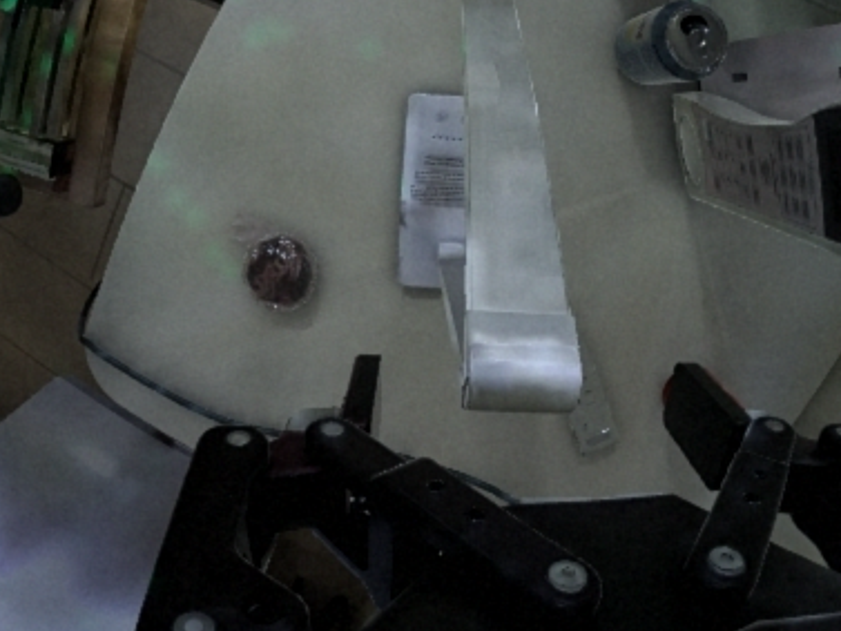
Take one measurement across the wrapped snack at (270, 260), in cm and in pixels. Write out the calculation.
Real size ≈ 7.1 cm
Edge pixels: (252, 298), (285, 232)
Apparent size = √((285 − 252)² + (298 − 232)²) = 74 px
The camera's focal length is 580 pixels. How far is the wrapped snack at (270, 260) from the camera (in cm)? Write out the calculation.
Depth = focal length × real size ÷ apparent size = 580 × 7.1 ÷ 74 = 55.6 cm
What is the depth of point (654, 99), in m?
0.52
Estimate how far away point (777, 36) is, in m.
0.35
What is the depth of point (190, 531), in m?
0.08
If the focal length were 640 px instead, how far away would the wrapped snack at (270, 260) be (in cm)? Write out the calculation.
Depth = focal length × real size ÷ apparent size = 640 × 7.1 ÷ 74 = 61.4 cm
